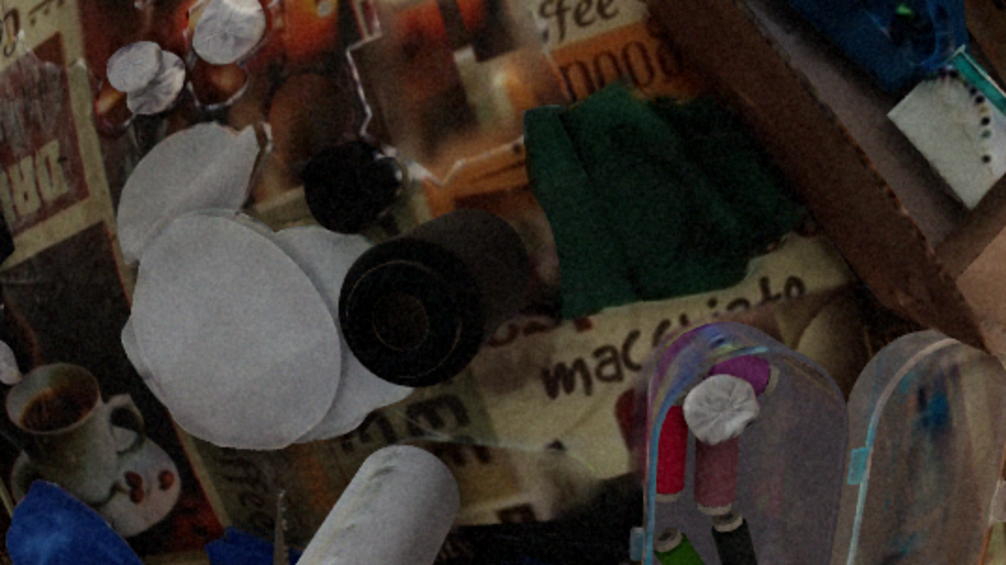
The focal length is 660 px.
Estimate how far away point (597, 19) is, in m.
0.264
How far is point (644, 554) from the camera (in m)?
0.205
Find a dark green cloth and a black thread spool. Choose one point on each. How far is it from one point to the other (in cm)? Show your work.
Dark green cloth: at (685, 191), depth ≈ 25.9 cm
Black thread spool: at (391, 302), depth ≈ 19.7 cm
Gap across the image ≈ 10.6 cm
Depth gap = 25.9 − 19.7 = 6.2 cm
Total distance = √(gap across the image² + depth gap²) = √(10.6² + 6.2²) = 12.3 cm
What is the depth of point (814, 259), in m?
0.266
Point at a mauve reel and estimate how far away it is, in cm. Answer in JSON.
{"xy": [715, 459], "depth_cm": 24.7}
